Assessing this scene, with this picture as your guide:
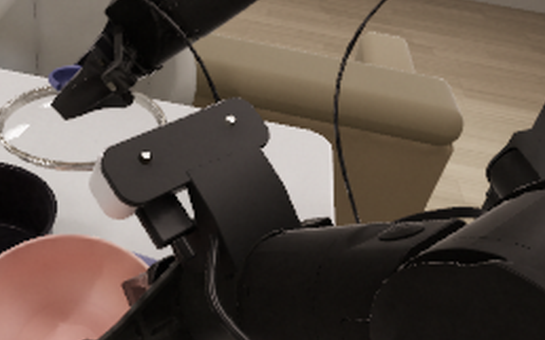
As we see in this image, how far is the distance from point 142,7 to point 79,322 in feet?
0.83

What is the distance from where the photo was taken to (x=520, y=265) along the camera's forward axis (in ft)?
0.38

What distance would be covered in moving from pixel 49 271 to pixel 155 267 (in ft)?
0.38

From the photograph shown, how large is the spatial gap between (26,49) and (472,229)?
1036mm

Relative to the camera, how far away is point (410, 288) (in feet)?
0.43

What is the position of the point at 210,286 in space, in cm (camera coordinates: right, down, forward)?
(-2.5, 4.3, 19.2)

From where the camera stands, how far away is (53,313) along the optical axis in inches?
13.04

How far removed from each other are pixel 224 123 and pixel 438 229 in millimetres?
102

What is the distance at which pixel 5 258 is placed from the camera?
0.29 meters

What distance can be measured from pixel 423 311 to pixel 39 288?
276 mm

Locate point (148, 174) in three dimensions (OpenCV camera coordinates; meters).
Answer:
(-0.050, 0.002, 0.199)

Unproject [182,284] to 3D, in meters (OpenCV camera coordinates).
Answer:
(-0.043, 0.052, 0.234)

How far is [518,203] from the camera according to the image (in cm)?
15.3

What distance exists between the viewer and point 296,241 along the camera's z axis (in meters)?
0.19

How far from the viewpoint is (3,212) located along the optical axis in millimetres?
553

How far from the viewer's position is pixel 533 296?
112 millimetres

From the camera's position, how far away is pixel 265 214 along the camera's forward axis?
0.22 m

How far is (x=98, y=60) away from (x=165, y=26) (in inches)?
2.44
